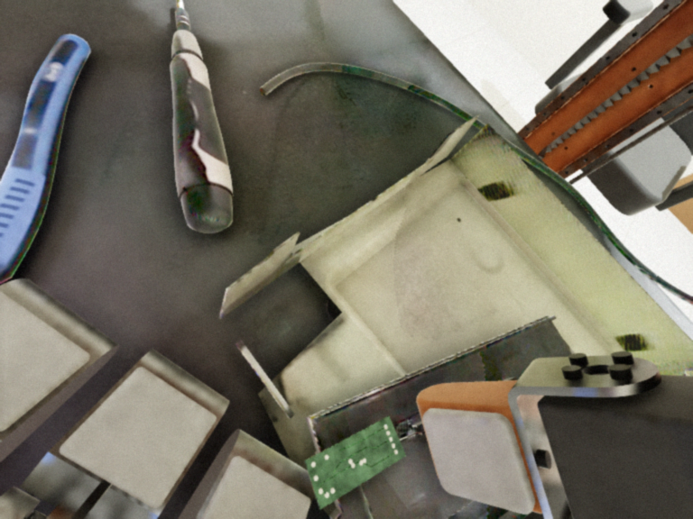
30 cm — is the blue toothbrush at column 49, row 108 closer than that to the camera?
yep

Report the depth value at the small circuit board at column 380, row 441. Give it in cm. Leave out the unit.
10.6

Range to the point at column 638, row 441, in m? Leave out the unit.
0.059

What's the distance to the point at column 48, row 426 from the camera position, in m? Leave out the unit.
0.102

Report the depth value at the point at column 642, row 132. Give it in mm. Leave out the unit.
956

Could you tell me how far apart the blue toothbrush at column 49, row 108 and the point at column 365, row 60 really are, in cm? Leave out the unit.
18.5

